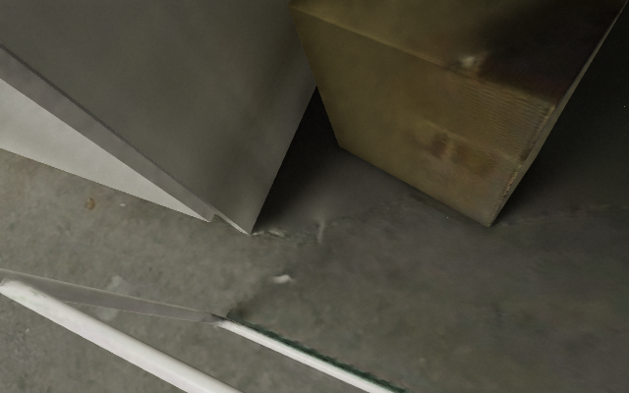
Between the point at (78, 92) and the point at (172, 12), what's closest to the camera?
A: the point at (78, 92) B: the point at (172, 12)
A: the point at (78, 92)
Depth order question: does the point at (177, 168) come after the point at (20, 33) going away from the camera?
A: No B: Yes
B: Yes
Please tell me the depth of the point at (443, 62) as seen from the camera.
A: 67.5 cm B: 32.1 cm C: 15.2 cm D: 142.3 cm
B: 32.1 cm
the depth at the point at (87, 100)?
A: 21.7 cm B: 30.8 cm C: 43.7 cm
B: 30.8 cm
